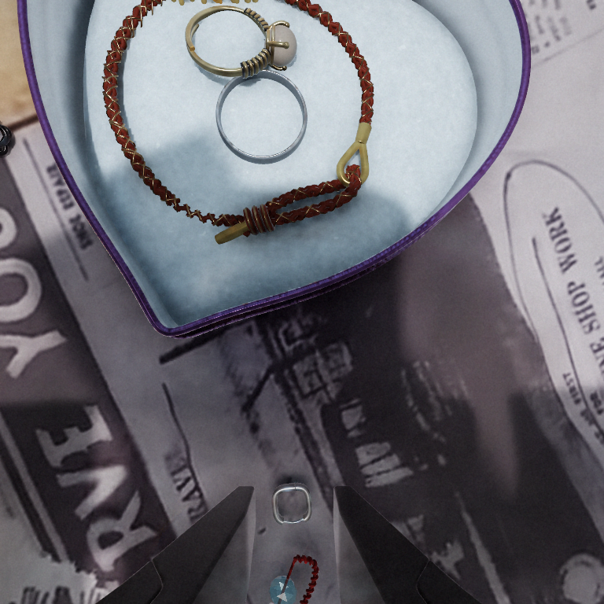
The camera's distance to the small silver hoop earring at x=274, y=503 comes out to 4.2 inches.
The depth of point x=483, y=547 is 4.3 inches.
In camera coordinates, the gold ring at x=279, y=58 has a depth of 3.6 inches.
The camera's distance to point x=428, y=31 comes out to 4.0 inches.
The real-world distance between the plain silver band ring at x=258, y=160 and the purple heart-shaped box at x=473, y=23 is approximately 2.5 inches.
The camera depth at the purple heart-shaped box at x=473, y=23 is 3.8 inches.
